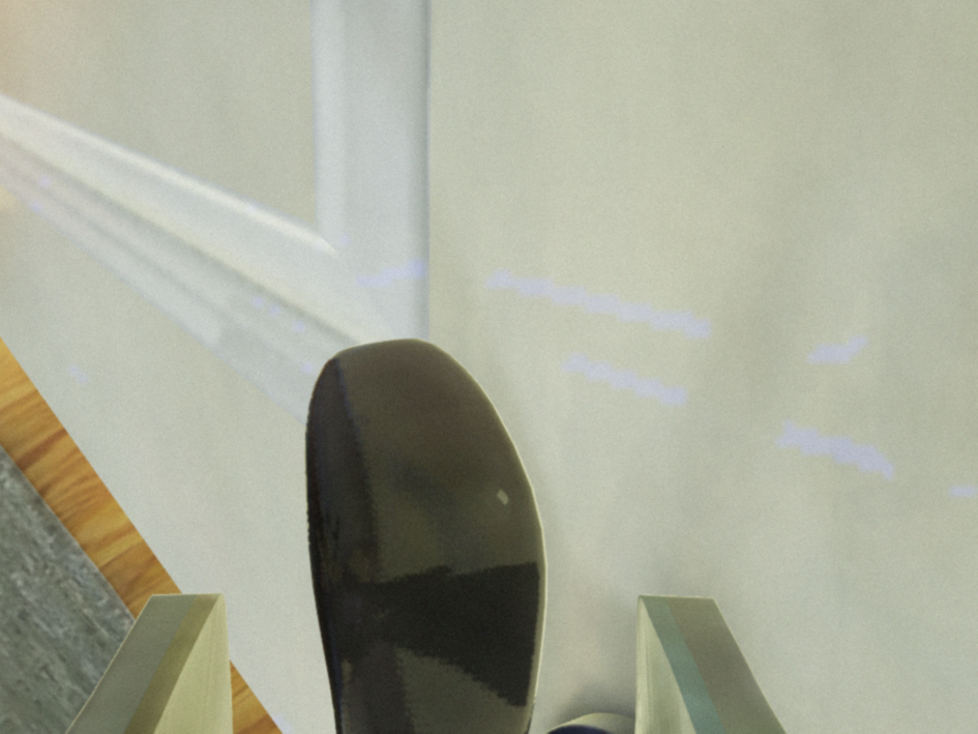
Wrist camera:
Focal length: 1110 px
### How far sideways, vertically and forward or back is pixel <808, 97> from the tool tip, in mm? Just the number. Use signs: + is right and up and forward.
41, 60, 16

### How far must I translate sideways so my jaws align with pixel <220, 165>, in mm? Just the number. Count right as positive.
-57

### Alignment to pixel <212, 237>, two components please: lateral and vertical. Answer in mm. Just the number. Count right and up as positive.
-67, 27

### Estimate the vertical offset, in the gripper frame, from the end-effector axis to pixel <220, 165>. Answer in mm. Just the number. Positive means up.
48

